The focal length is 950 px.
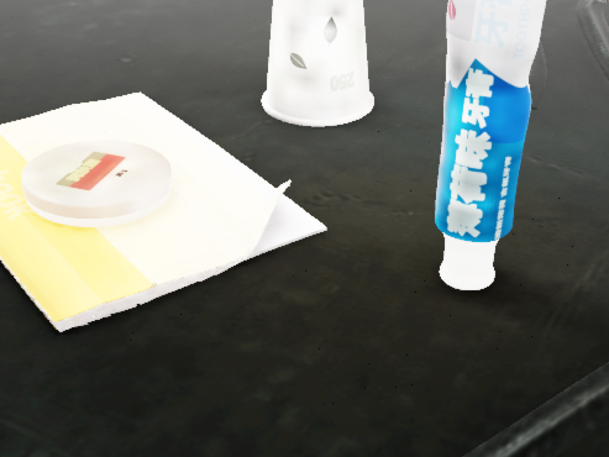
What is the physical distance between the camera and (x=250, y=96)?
646 mm

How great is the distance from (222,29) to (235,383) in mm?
424

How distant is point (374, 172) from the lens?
1.820ft

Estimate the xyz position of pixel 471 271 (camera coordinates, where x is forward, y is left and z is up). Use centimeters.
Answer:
(44.8, -7.9, -2.0)

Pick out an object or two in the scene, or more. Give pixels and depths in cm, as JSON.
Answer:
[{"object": "white round container", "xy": [109, 221], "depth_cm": 49.0}]

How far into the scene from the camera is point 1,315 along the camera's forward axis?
0.439 m

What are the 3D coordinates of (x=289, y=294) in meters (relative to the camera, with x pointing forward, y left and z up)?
(0.452, 0.007, -0.031)

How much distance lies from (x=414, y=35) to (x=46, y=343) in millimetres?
430

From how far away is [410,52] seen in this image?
2.343 feet

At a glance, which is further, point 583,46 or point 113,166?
point 583,46

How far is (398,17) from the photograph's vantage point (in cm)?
77.8

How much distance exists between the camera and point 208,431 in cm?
37.4

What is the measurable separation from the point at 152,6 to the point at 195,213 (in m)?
0.352

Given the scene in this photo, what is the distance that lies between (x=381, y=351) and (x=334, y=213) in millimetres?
120

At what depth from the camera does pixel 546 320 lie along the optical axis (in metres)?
0.433

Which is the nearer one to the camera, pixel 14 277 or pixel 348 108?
pixel 14 277

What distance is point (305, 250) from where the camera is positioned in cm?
48.4

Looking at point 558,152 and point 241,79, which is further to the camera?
point 241,79
